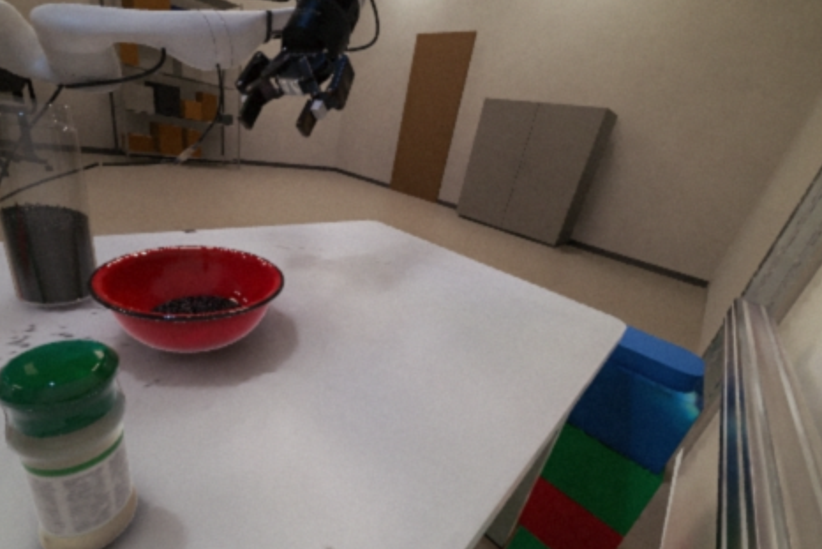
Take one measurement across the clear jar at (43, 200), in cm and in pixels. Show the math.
Actual size ≈ 18.0 cm
Edge pixels: (18, 97), (68, 303)
Size in the image = sqrt((68 - 18)^2 + (303 - 97)^2) = 212 px
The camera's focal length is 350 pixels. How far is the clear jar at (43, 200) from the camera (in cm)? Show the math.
Distance from the camera = focal length * actual size / size in the image = 350 * 18.0 / 212 = 29.7 cm
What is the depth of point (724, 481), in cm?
35.7
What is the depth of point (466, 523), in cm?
21.5
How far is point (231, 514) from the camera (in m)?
0.196
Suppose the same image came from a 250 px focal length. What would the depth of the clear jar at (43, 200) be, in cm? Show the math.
Distance from the camera = focal length * actual size / size in the image = 250 * 18.0 / 212 = 21.2 cm
